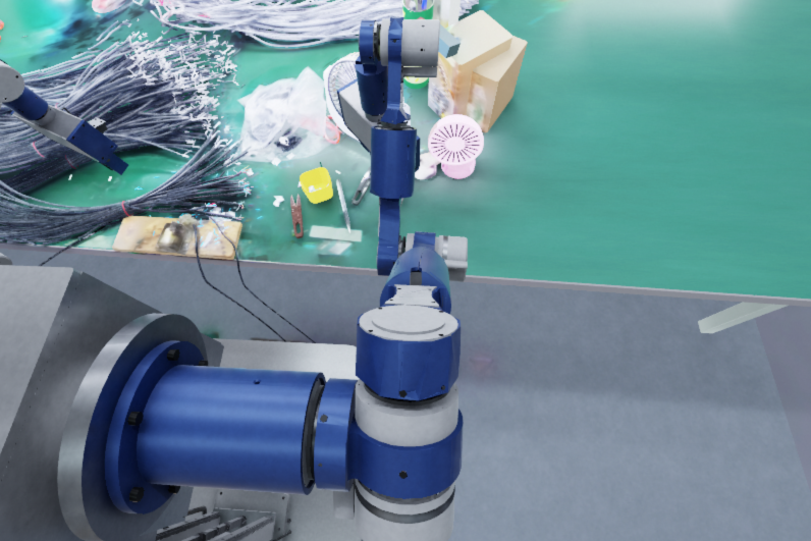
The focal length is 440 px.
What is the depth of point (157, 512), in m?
0.338
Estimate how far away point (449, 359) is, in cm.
28.9
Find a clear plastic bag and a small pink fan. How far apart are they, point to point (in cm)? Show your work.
Clear plastic bag: at (290, 102), depth ~ 98.7 cm
Small pink fan: at (465, 136), depth ~ 85.2 cm
Offset in the image plane ~ 37.9 cm
Depth offset = 98.7 - 85.2 = 13.5 cm
Distance = sqrt(offset in the image plane**2 + depth offset**2) = sqrt(37.9**2 + 13.5**2) = 40.2 cm
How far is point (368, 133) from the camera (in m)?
0.685
